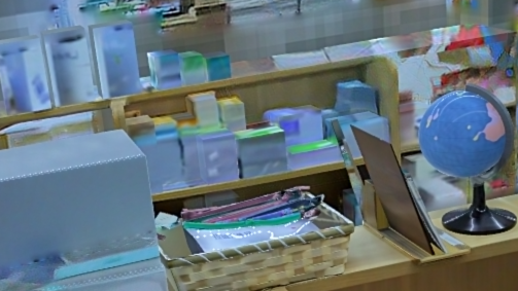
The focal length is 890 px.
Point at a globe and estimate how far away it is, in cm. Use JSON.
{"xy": [455, 123], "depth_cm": 144.6}
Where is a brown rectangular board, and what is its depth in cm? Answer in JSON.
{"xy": [403, 229], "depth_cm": 151.2}
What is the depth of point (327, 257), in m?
1.42
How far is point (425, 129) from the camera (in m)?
1.49
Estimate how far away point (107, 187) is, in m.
1.29
